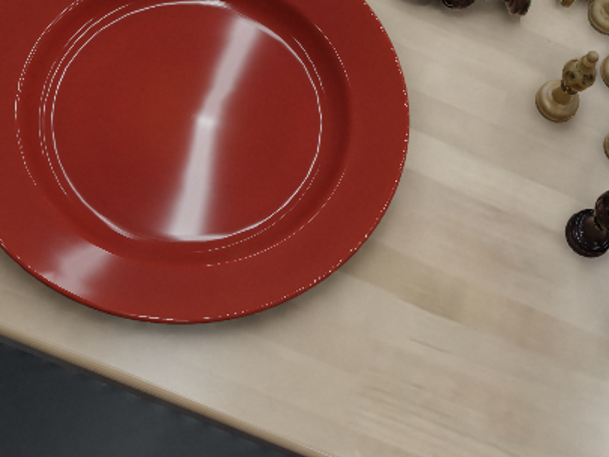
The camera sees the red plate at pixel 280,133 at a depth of 543 mm.
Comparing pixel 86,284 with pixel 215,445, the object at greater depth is pixel 215,445.
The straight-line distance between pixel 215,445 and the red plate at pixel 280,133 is 997 mm.
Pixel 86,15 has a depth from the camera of 547 mm.
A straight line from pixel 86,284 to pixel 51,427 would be 1022 mm long.
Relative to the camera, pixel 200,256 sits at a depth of 512 mm.
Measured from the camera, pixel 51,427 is 1434 mm away.
